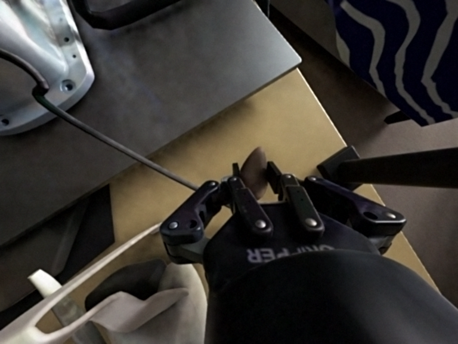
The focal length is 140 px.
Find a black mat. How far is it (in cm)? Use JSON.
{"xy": [93, 231], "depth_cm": 20.8}
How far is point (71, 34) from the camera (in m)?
0.17
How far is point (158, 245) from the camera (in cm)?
21.4
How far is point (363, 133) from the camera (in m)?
1.01
